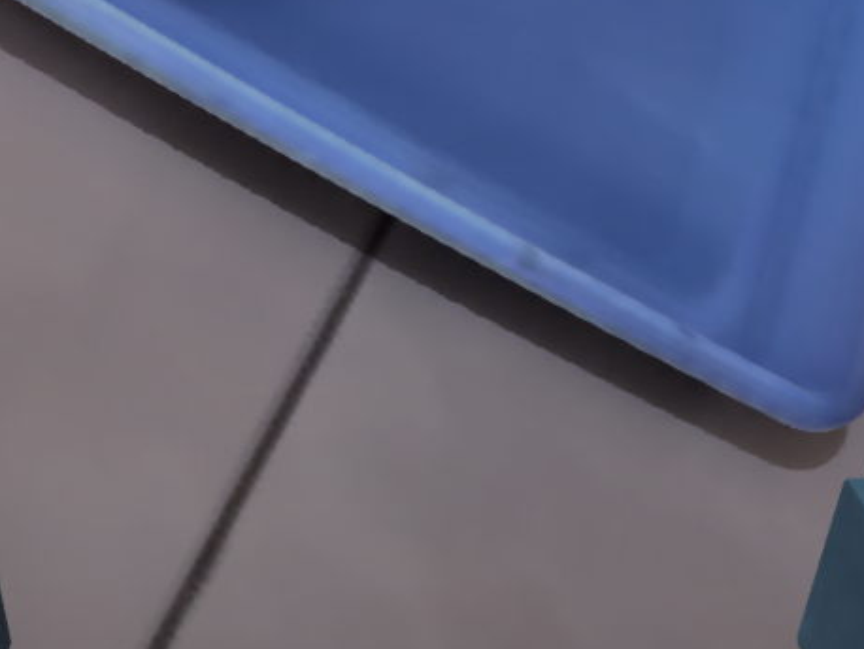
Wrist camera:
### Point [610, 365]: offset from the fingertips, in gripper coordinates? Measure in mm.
right by 65 mm, then down by 71 mm, then forward by 152 mm

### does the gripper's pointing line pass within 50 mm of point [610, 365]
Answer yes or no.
no

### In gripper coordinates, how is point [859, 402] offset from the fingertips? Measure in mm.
right by 118 mm, then down by 66 mm, then forward by 128 mm

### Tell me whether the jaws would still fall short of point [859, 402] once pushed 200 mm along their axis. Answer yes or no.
no

